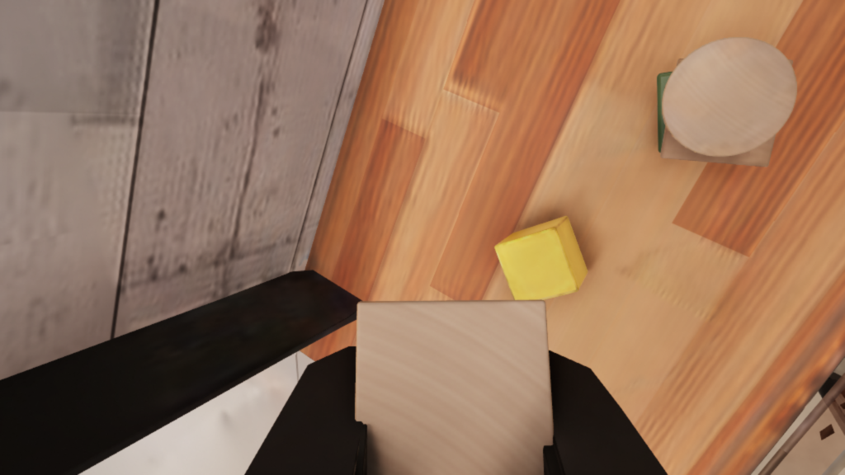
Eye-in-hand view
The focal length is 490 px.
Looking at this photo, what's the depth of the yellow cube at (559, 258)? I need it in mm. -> 203
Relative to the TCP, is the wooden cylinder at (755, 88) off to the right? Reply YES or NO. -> YES
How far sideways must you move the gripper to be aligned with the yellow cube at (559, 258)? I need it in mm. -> 52 right
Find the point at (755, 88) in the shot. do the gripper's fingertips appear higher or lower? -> lower
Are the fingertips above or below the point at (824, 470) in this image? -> above
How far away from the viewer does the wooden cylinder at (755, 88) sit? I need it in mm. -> 115
